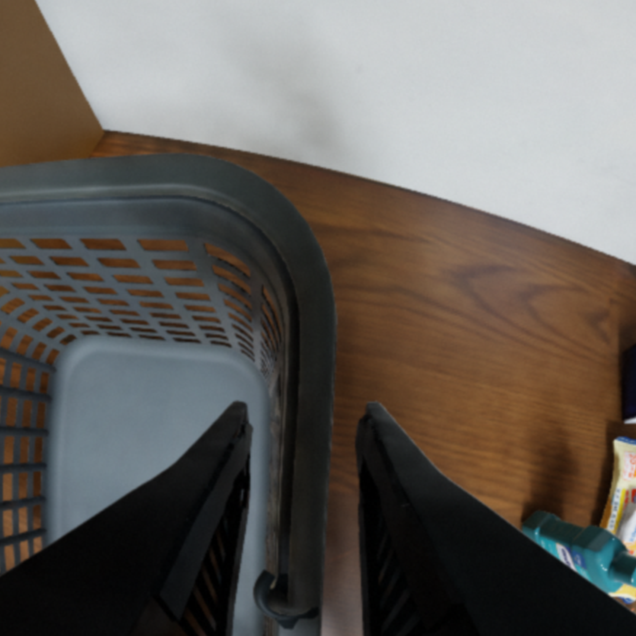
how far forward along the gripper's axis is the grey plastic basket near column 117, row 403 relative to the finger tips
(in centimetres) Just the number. 21
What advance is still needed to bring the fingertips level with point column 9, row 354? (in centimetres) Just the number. 16
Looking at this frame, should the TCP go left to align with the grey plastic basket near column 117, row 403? Yes.
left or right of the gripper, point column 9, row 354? left
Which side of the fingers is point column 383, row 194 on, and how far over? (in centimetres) right by 8
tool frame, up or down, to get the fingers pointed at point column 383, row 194 down
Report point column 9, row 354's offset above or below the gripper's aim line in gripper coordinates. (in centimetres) down by 11
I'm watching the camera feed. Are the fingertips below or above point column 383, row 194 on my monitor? Below.
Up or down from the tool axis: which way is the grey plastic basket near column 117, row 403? down
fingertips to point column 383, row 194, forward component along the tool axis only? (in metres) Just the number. 0.41
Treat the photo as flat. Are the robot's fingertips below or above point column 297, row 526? Above.
